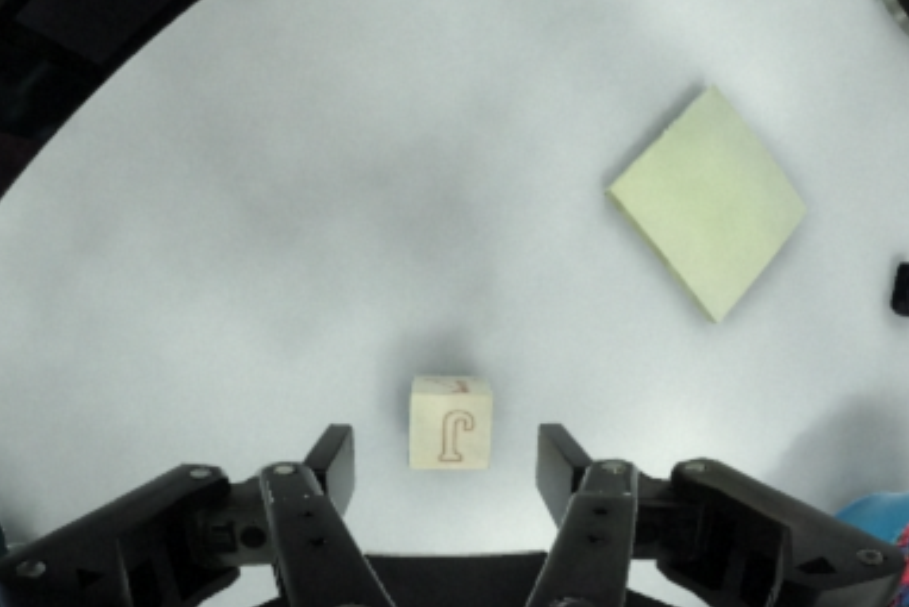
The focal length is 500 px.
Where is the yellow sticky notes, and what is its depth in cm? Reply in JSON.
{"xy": [693, 220], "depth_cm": 19.0}
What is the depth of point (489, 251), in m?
0.199
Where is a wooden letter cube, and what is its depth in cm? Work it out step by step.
Pixel: (455, 441)
Edge pixels: (409, 422), (492, 422)
Size in pixels = 492 - 409 = 83 px
Actual size: about 3.0 cm
Distance from the camera = focal length * actual size / size in pixels = 500 * 3.0 / 83 = 18.1 cm
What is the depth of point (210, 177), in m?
0.199
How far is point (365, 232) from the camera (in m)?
0.199
